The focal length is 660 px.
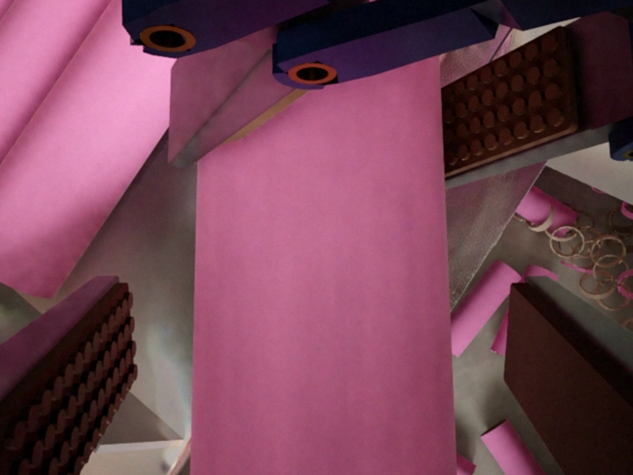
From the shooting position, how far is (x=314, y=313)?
0.112 meters

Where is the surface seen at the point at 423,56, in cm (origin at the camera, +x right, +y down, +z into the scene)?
(1.3, -2.1, 7.7)

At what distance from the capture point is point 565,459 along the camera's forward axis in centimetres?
9.7

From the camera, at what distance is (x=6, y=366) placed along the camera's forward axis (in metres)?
0.084

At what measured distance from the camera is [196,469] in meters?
0.121

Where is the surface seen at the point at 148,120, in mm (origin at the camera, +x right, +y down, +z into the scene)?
(-77, -54, 301)

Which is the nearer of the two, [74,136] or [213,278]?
[213,278]

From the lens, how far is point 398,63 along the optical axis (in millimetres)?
79

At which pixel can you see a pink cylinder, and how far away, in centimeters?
[489,284], 109.4 centimeters

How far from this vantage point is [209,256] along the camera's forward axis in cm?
12.4

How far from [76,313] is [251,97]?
0.044m

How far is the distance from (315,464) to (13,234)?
226 mm

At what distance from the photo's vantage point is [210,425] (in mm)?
118

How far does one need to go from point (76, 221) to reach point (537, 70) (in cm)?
23.0

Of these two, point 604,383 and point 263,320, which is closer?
point 604,383

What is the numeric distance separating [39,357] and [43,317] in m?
0.015

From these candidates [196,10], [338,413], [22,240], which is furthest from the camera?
[22,240]

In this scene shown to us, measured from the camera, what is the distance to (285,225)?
0.378 ft
